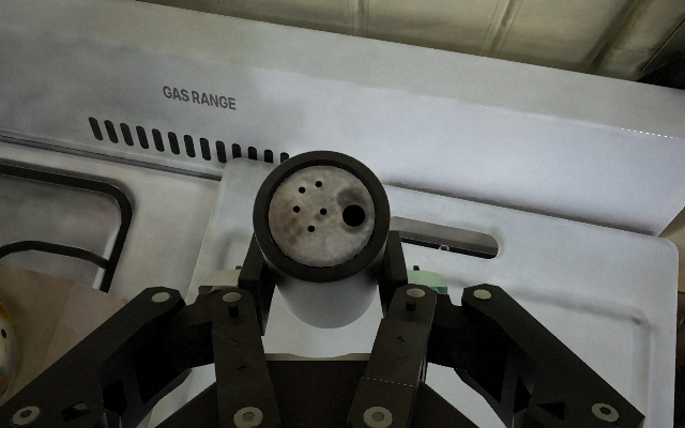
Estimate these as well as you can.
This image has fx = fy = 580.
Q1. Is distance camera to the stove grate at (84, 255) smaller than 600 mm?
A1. Yep.

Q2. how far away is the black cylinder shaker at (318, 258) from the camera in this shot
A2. 153 mm.

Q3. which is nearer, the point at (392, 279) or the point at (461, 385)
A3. The point at (392, 279).

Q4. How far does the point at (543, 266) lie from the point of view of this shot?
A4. 349 mm.

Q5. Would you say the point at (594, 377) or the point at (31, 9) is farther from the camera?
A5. The point at (31, 9).

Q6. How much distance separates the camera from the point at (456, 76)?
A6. 320 mm.

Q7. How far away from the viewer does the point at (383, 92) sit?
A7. 322 mm.

